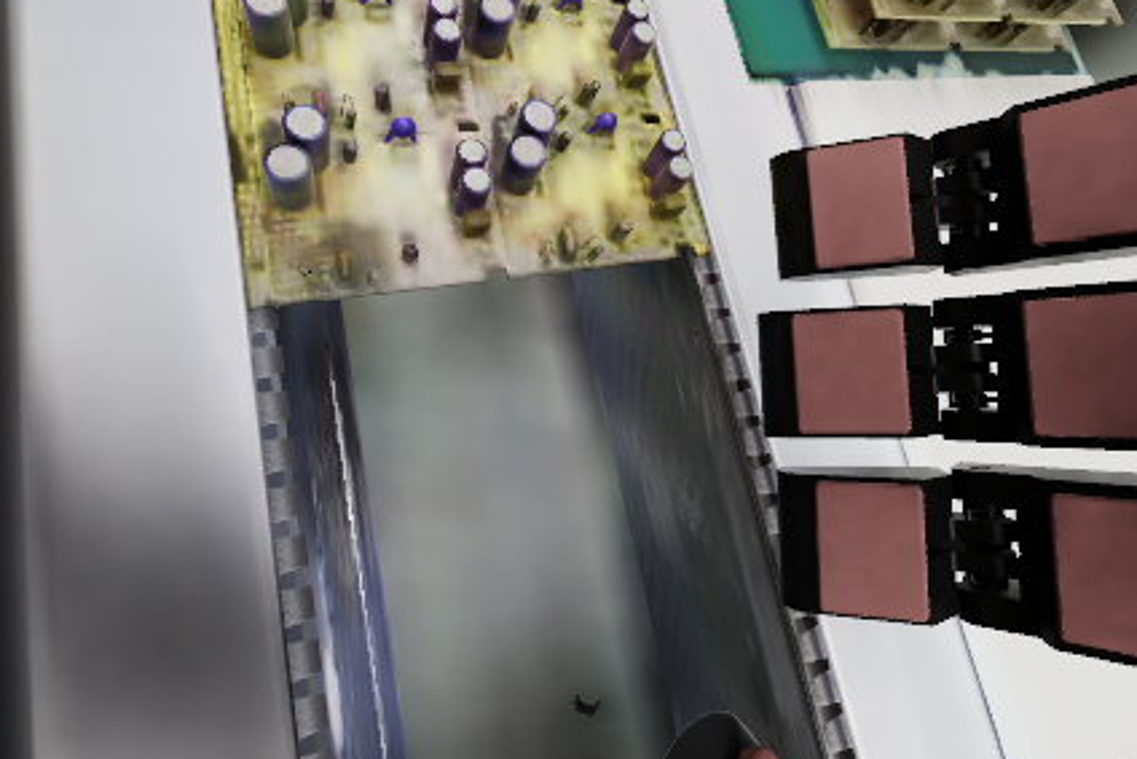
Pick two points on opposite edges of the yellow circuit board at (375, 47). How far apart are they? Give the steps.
True size ≈ 13.6 cm
Opposite edges: (220, 66), (648, 15)
Size in pixels = √((648 − 220)² + (66 − 15)²) = 431 px
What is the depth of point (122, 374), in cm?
17.3
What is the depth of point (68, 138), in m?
0.185
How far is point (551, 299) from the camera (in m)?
0.358
